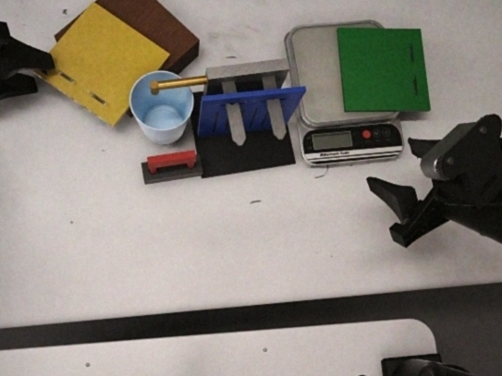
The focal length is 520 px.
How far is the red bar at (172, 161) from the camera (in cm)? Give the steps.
Actual size ≈ 5.8 cm
Edge pixels: (147, 165), (195, 158)
Size in the image = √((195 − 147)² + (165 − 158)²) = 49 px
Distance from the camera = focal length × actual size ÷ size in the image = 520 × 5.8 ÷ 49 = 61.6 cm
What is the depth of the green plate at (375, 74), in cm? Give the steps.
Actual size ≈ 12.2 cm
Edge pixels: (340, 69), (426, 69)
Size in the image = 426 − 340 = 86 px
Distance from the camera = focal length × actual size ÷ size in the image = 520 × 12.2 ÷ 86 = 73.8 cm
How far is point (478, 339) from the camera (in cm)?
146.6
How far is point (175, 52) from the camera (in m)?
0.67
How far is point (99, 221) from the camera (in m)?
0.66
